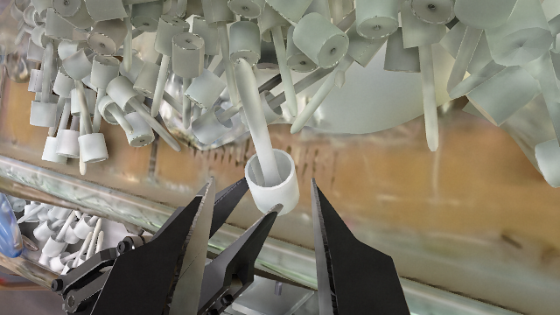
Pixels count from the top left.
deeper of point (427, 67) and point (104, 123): Point (104, 123).
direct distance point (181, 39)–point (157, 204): 119 mm.
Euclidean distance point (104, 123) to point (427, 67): 272 mm.
